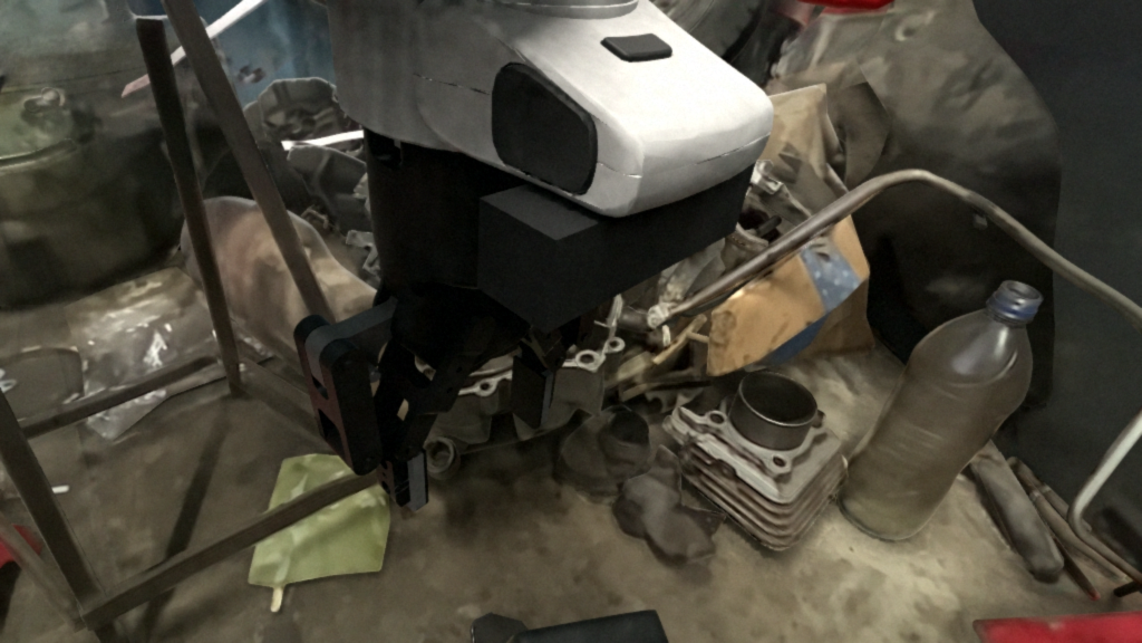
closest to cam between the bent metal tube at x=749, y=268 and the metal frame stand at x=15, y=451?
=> metal frame stand
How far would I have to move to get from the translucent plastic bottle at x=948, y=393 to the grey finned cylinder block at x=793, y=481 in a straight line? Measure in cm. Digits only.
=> 14.9
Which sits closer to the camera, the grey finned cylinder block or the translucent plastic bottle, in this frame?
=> translucent plastic bottle
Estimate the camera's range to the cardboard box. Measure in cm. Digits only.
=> 56.2
